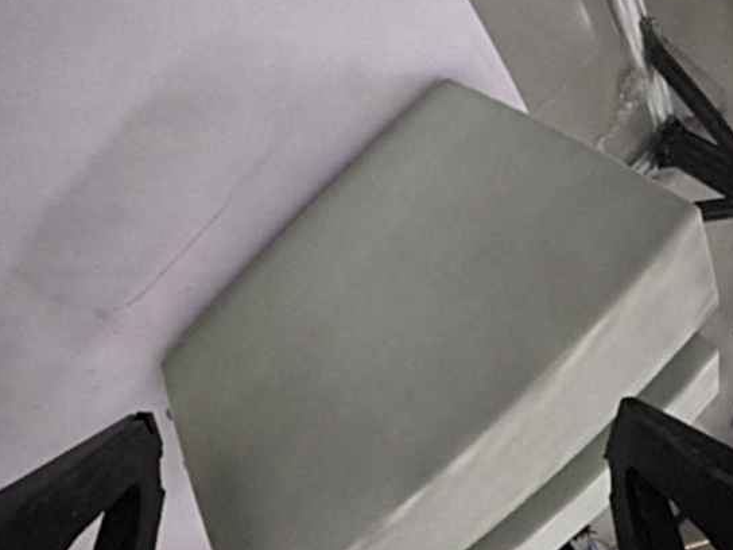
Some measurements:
<question>distance from camera to point (81, 231)?</question>
<answer>approximately 8.5 inches</answer>
<question>does the grey-green box at (419, 398) exceed 20 inches in distance from the camera
(yes/no)</question>
<answer>no</answer>
<question>How long would a straight line from the grey-green box at (419, 398) to point (50, 146) be?</question>
<answer>approximately 6.9 inches</answer>
<question>Given point (196, 363) and point (508, 432), return the one farther from the camera.</question>
<answer>point (196, 363)</answer>
<question>How much larger is the depth of point (161, 316) than that of point (68, 454)?</question>
<answer>approximately 7.2 inches</answer>
<question>how far away is point (50, 146) from the camera in this shot</question>
<answer>approximately 7.5 inches</answer>
